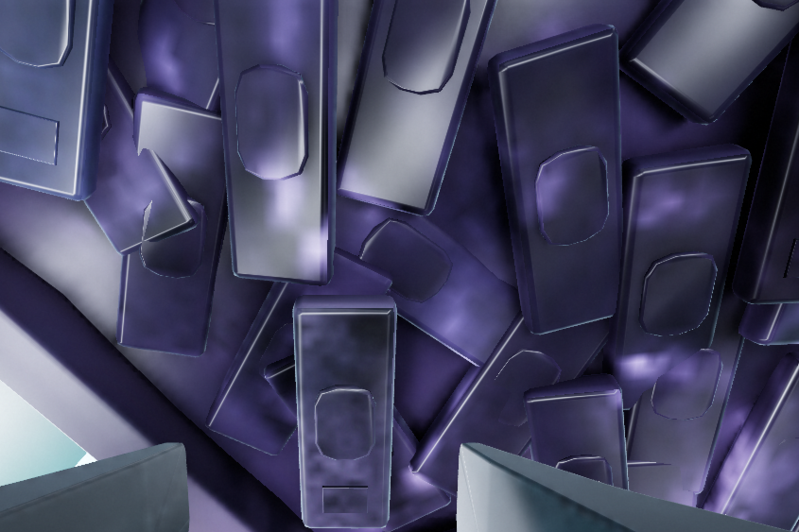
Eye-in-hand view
how far is the surface at (679, 104) off the gripper centerline, left or right?
A: right: 2 in B: left: 2 in
A
Should you shift left or right to be lined up with the surface at (200, 34)?
A: left B: right
A
Does the robot need to move its hand up or down, as its camera sees things, to point at the surface at (200, 34)?
A: down B: up
B
What up/down adjustment of the end effector, in its own frame, centers it on the surface at (679, 104)?
A: up: 2 in B: down: 2 in
A
